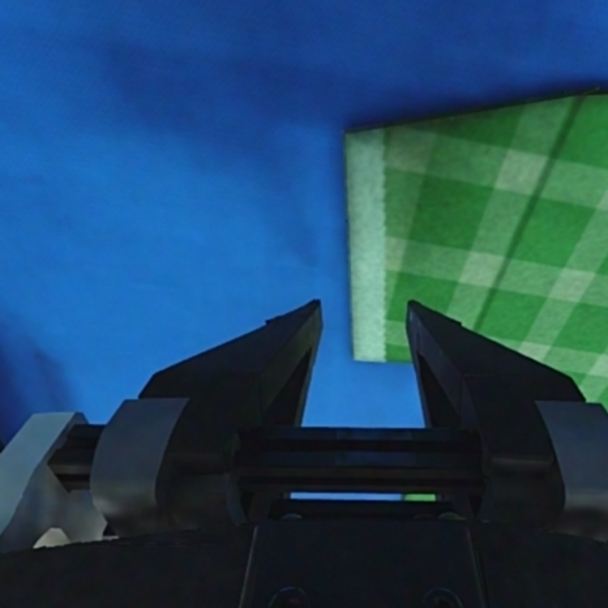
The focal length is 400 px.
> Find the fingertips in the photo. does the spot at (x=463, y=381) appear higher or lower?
The spot at (x=463, y=381) is lower in the photo.
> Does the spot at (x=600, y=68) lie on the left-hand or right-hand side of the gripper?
The spot at (x=600, y=68)? right.
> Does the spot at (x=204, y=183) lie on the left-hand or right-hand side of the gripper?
The spot at (x=204, y=183)? left.
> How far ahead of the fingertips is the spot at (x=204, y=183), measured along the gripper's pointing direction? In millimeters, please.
Still 17 mm.
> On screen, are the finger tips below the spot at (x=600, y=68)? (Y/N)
Y.
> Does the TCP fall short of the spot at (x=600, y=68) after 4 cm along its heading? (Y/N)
N
